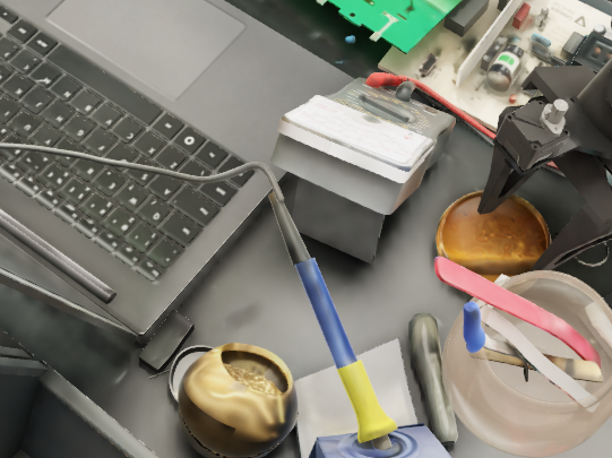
Q: I'm about to grab the gold pot. How wide is it?
A: Around 7.1 centimeters.
Q: What is the true 3D distance from the gold pot at (227, 408) to the grey multimeter at (381, 137)?
A: Around 18.3 centimeters.
